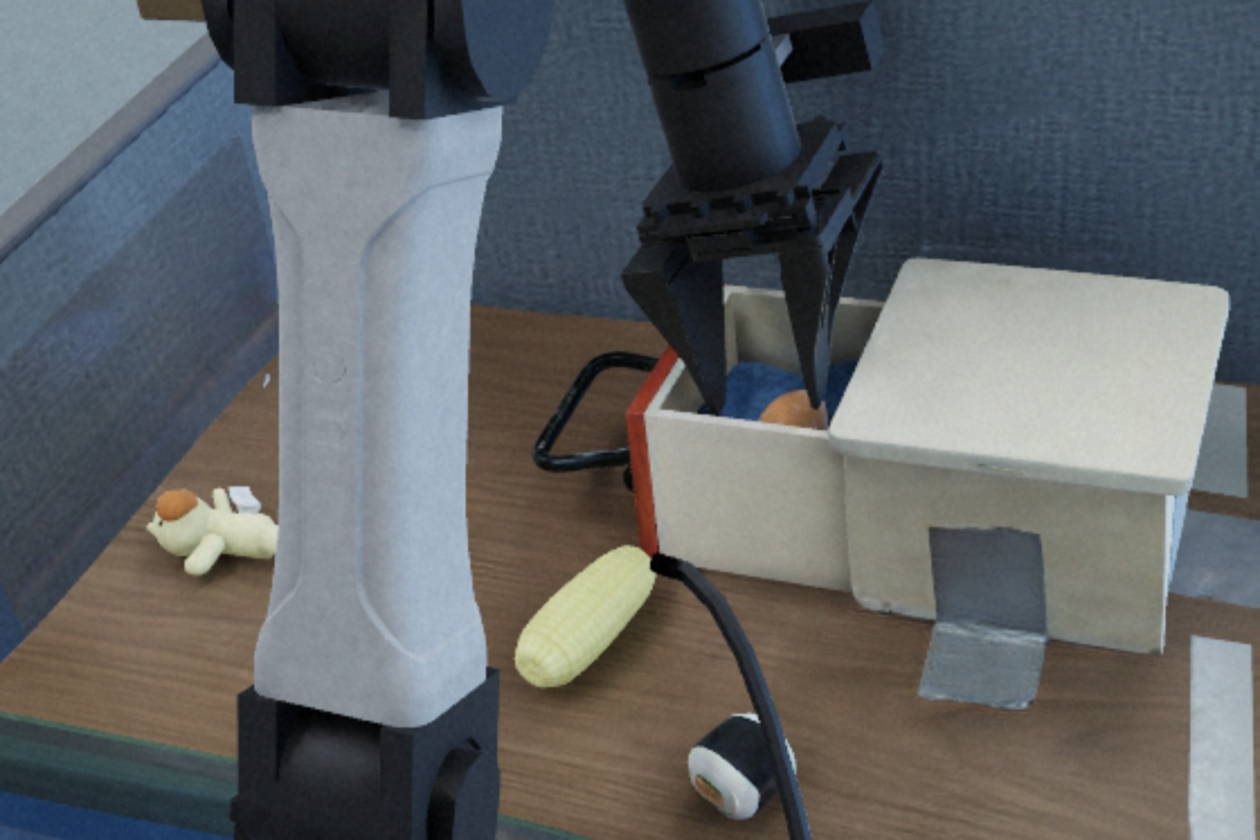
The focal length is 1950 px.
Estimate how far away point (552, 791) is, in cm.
81.8
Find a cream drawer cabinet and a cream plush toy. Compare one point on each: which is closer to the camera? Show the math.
Cream drawer cabinet: pixel (991, 356), depth: about 86.2 cm
Cream plush toy: pixel (183, 525), depth: about 96.7 cm
Depths: 86.2 < 96.7
Closer: cream drawer cabinet
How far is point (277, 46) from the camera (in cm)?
58.2
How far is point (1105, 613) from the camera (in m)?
0.837
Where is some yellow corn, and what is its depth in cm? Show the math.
Location: (590, 631)
Opposite edges: (559, 590), (610, 641)
Size in pixels = sqrt((610 - 559)^2 + (641 - 590)^2) = 72 px
True size: about 3.2 cm
Distance = focal length * true size / size in pixels = 1950 * 3.2 / 72 = 86.7 cm
